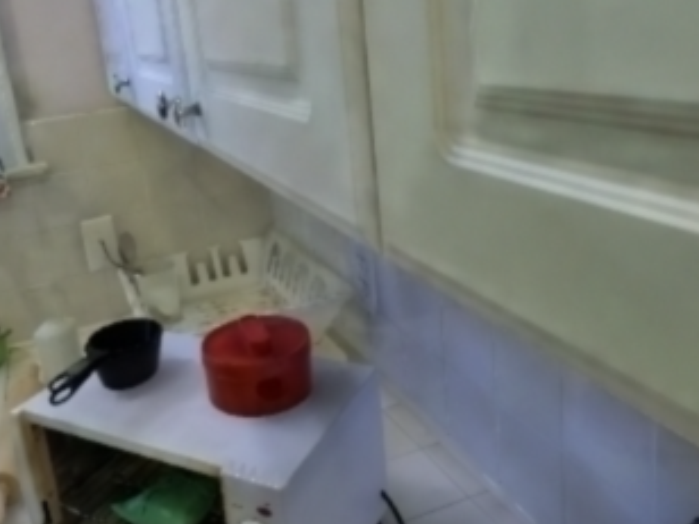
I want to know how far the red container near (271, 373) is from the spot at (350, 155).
411 mm

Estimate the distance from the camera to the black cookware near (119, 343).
832 mm

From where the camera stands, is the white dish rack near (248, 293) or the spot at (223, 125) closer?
the spot at (223, 125)

